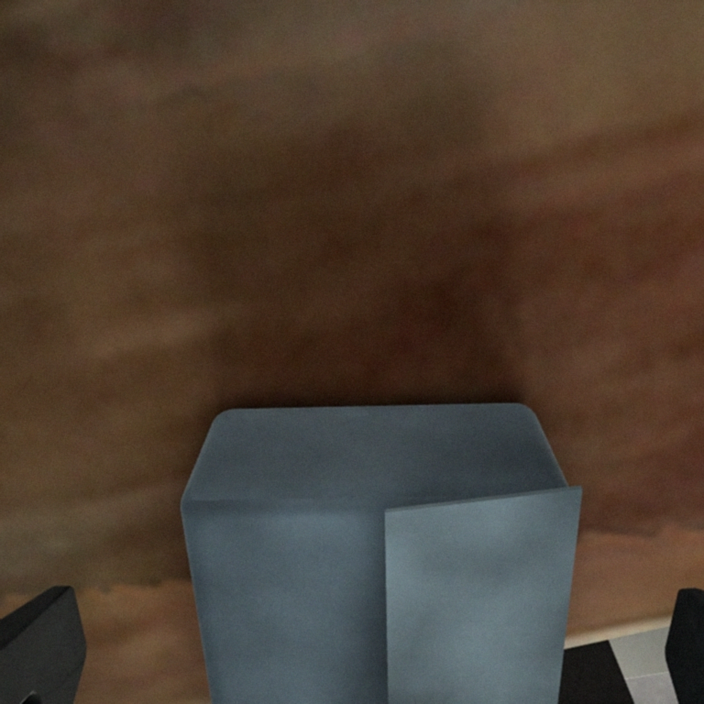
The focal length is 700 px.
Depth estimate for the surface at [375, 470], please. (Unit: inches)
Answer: 3.7
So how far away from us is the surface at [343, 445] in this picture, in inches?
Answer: 3.9
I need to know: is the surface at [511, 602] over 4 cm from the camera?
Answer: Yes.
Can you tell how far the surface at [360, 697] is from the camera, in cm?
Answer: 10.2
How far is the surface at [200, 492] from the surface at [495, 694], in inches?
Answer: 2.0
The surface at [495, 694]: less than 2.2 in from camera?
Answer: No.
